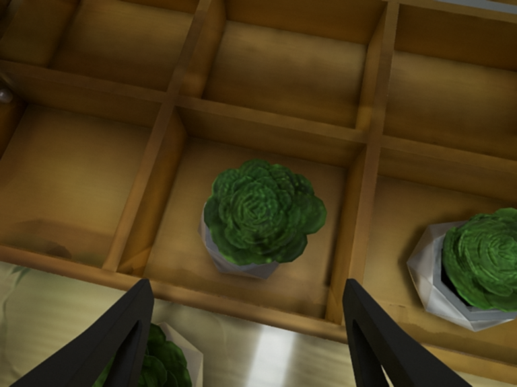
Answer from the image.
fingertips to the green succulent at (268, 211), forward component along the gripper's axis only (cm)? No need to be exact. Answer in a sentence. Depth-wise, along the approach, the green succulent at (268, 211) lies in front of the fingers by 6 cm.
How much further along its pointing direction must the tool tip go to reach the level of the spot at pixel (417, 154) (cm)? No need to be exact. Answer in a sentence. Projected onto the approach axis, the distance from the fingertips to the spot at pixel (417, 154) comes to 9 cm.
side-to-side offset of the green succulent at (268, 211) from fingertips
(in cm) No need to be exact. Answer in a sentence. The off-center distance of the green succulent at (268, 211) from the gripper centerline is 1 cm to the right.
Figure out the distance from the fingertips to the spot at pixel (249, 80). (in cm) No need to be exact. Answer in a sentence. The distance from the fingertips to the spot at pixel (249, 80) is 19 cm.
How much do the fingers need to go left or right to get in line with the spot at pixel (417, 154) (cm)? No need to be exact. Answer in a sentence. For the fingers to line up with the spot at pixel (417, 154), the hand should shift 10 cm to the right.
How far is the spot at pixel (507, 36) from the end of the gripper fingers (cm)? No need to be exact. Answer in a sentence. Measured at the fingertips, my distance to the spot at pixel (507, 36) is 27 cm.
